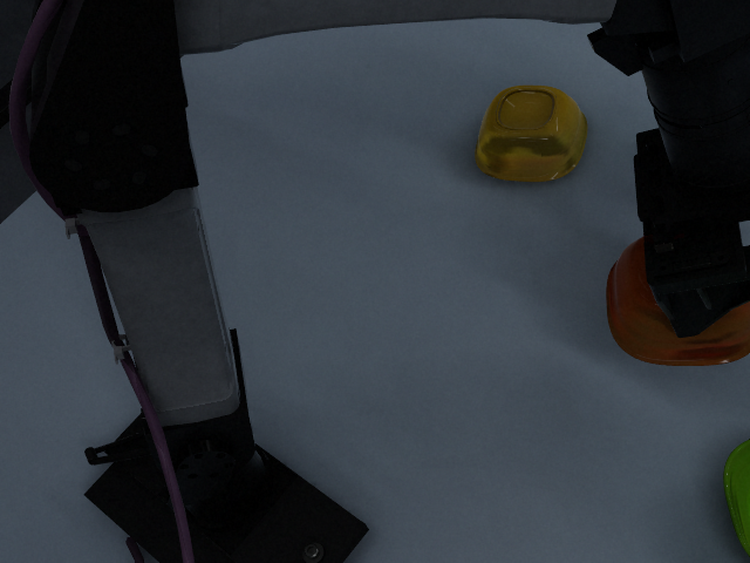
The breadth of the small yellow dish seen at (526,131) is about 9.5 centimeters.
